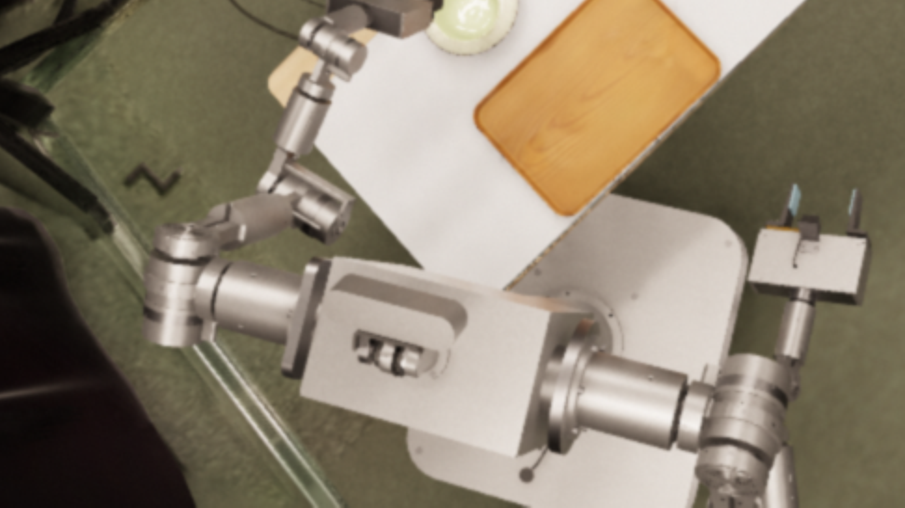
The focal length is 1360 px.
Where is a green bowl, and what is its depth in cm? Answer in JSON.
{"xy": [468, 8], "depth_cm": 237.9}
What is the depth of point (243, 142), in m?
3.19
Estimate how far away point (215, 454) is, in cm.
309.8
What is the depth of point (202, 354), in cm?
308.4
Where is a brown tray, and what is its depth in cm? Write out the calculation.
Position in the image: (617, 54)
Opposite edges: (515, 170), (677, 14)
Apparent size = √((677 − 515)² + (170 − 14)²) = 225 px
True size ≈ 38.2 cm
Distance from the camera = focal length × true size ÷ apparent size = 1360 × 38.2 ÷ 225 = 230.9 cm
